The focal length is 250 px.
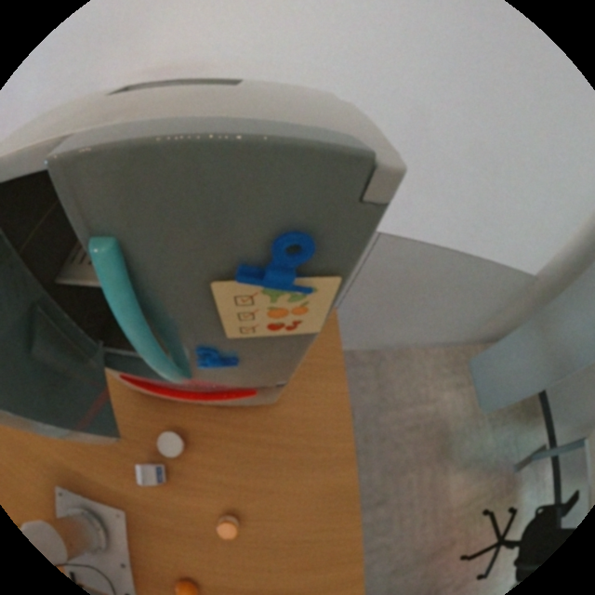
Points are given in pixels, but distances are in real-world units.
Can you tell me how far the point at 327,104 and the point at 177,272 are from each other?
17.4cm

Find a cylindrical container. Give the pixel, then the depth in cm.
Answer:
(228, 533), 32.0 cm

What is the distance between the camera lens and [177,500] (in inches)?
14.90

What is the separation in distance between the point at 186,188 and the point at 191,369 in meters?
0.263

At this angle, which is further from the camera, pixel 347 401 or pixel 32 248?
pixel 347 401

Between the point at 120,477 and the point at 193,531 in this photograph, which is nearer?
the point at 193,531

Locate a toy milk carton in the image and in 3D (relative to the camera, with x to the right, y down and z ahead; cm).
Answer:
[150, 475], at (-29.1, 35.2, 34.3)

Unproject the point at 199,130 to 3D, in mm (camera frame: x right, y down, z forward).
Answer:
(-39, -66, 79)

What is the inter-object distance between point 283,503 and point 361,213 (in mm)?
594

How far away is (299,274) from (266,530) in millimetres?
580

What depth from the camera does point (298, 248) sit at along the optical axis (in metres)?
0.137

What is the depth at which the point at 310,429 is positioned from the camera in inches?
21.41

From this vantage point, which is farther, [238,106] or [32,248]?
[32,248]

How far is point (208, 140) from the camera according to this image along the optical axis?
7.9cm

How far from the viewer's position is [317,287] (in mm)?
163

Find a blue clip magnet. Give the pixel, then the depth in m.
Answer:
(210, 358), 0.253 m

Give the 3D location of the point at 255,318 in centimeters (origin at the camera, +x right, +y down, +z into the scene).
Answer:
(-3.2, 1.6, 18.7)

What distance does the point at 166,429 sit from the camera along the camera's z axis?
1.542ft

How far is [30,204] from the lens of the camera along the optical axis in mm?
151

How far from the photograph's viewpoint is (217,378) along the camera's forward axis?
33.3 centimetres
